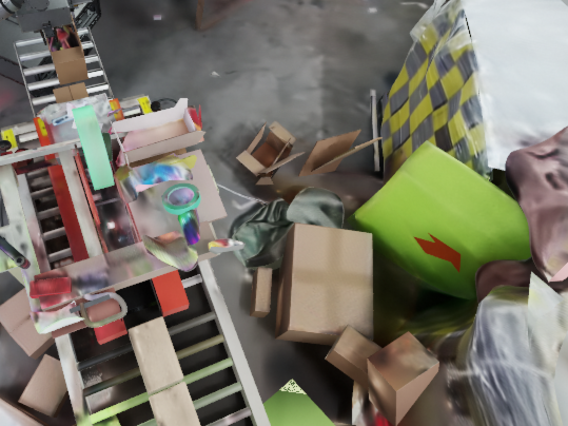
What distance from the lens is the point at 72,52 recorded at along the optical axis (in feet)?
5.783

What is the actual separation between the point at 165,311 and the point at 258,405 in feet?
1.330

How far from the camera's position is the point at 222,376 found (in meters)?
1.695

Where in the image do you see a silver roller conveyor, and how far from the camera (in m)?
(42,69), 1.860 m

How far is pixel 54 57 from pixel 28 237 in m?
0.702

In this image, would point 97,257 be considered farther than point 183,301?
No

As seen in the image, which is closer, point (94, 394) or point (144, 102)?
point (94, 394)

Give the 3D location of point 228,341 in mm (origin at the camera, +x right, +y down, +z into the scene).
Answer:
(-182, 406, 1671)

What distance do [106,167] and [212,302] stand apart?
2.180 feet

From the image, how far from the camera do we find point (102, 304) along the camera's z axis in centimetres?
135.5

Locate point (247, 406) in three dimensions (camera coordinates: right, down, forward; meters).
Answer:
(-0.120, 0.607, 1.668)

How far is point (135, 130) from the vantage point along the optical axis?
5.128 feet

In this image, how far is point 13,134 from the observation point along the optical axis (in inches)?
68.72

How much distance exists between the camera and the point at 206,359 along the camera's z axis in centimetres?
170.2

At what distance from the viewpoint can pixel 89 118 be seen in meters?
1.189

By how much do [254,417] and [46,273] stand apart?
0.752 meters

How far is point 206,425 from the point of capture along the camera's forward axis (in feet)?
5.365

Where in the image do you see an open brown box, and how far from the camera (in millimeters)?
[277, 148], 2586 millimeters

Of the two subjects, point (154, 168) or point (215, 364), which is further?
point (215, 364)
